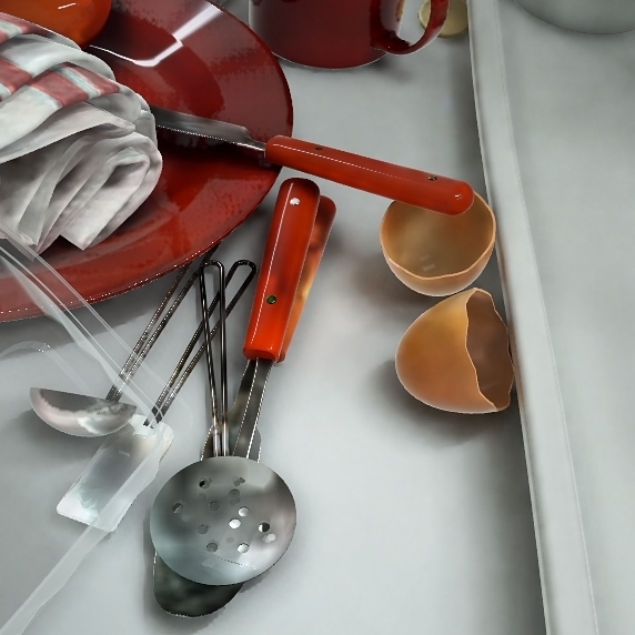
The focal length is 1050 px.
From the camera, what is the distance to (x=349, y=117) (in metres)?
0.50

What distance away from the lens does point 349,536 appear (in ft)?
1.14

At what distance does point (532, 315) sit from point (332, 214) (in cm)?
10.3

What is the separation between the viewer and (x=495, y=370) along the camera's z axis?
0.39 metres

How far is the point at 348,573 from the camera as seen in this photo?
13.33 inches

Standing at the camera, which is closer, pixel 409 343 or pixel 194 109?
pixel 409 343

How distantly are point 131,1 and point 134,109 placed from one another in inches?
5.97

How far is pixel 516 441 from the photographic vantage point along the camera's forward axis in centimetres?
38.1

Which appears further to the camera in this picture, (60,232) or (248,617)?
(60,232)

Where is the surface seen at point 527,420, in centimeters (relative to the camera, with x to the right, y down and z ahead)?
(7.0, 3.4, 34.9)

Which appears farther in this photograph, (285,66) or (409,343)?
(285,66)

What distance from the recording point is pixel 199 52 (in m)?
0.50

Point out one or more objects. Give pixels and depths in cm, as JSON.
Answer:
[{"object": "skimmer", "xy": [223, 571], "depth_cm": 32.8}, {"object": "red-handled spoon", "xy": [298, 217], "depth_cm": 41.6}, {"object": "red-handled knife", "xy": [385, 173], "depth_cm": 40.6}, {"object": "metal utensil", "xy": [188, 285], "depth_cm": 41.4}]

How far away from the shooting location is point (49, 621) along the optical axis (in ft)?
1.05

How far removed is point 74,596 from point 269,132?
21.5 cm

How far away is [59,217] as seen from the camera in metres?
0.41

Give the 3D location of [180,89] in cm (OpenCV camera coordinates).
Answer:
(-6.4, -10.7, 49.2)

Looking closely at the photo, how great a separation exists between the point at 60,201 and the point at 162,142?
0.08 m
